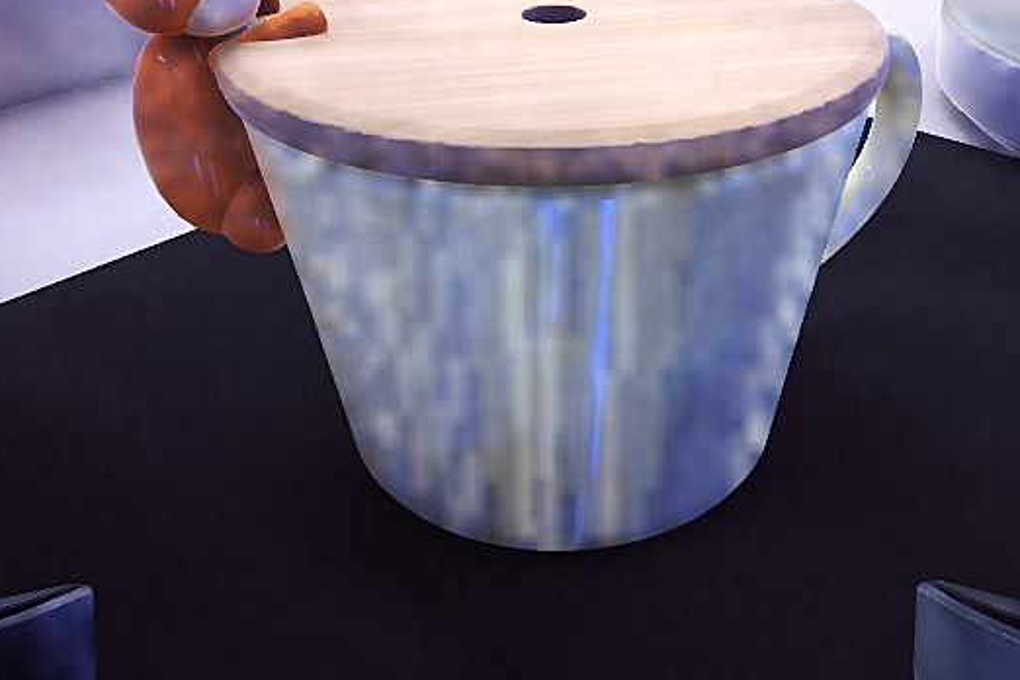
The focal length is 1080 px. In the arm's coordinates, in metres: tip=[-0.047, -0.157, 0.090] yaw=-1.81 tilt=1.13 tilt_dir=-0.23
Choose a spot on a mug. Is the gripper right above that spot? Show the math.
Mug: pixel (467, 348)
Spot straight below the gripper: below the image
Offset right in the image ≈ -0.009 m
Offset up in the image ≈ 0.044 m
Image right, in the arm's axes = (cos(yaw), sin(yaw)) = (cos(-1.81), sin(-1.81)) = (-0.237, -0.972)
Image up, in the arm's axes = (-sin(yaw), cos(yaw)) = (0.972, -0.237)
Move = offset right × image right + offset up × image up = -0.009 × (-0.237, -0.972) + 0.044 × (0.972, -0.237) = (0.045, -0.002) m
Goal = tip + move = (-0.047, -0.157) + (0.045, -0.002) = (-0.002, -0.159) m
Distance to move = √(0.045² + (-0.002)²) = 0.045 m
Lined up (within 0.02 m)? 0.045 ≥ 0.02, so no
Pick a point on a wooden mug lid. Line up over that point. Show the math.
Wooden mug lid: pixel (477, 30)
Spot straight below the gripper: below the image
Offset right in the image ≈ -0.008 m
Offset up in the image ≈ 0.080 m
Image right, in the arm's axes = (cos(yaw), sin(yaw)) = (cos(-1.81), sin(-1.81)) = (-0.237, -0.972)
Image up, in the arm's axes = (-sin(yaw), cos(yaw)) = (0.972, -0.237)
Move = offset right × image right + offset up × image up = -0.008 × (-0.237, -0.972) + 0.080 × (0.972, -0.237) = (0.080, -0.011) m
Goal = tip + move = (-0.047, -0.157) + (0.080, -0.011) = (0.033, -0.168) m
Distance to move = √(0.080² + (-0.011)²) = 0.081 m
Lined up before moving (within 0.02 m)? 0.081 ≥ 0.02, so no
